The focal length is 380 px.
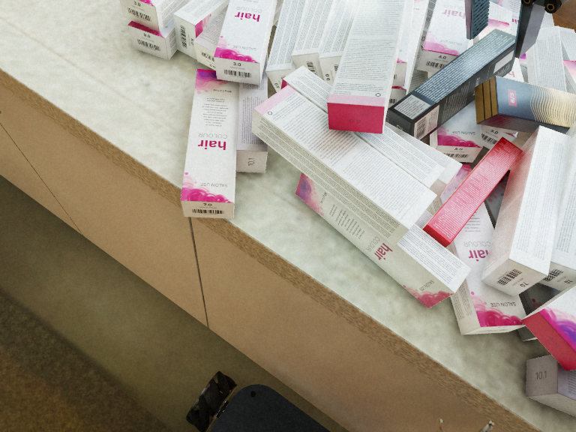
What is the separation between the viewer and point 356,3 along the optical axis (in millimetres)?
414

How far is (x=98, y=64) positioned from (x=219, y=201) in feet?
0.783

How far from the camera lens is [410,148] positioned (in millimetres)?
329

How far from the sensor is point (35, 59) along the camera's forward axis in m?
0.415

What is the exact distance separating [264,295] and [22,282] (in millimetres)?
971

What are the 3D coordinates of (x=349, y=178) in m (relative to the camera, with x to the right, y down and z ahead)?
(0.049, -0.030, 0.303)

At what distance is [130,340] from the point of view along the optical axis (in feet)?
3.625

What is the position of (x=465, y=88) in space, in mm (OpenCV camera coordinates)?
(177, -127, 378)

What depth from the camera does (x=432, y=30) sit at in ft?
1.396

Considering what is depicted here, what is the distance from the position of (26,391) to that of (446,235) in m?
1.167

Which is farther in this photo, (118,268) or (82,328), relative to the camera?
(118,268)

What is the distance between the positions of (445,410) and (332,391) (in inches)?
12.30

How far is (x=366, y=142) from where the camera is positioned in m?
0.326

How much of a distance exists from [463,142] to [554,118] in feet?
0.273

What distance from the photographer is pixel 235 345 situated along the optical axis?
0.989 metres

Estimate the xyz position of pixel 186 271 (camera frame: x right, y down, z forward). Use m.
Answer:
(-0.191, 0.105, 0.714)

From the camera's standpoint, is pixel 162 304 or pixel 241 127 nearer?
pixel 241 127

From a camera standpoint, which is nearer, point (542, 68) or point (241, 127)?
point (241, 127)

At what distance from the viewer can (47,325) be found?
109.3 cm

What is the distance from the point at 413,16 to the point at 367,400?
1.918 ft

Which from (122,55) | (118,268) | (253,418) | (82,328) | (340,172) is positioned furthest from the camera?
(118,268)

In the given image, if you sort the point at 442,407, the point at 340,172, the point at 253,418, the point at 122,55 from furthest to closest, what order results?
the point at 253,418 > the point at 442,407 > the point at 122,55 > the point at 340,172

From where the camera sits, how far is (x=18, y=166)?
2.953 ft
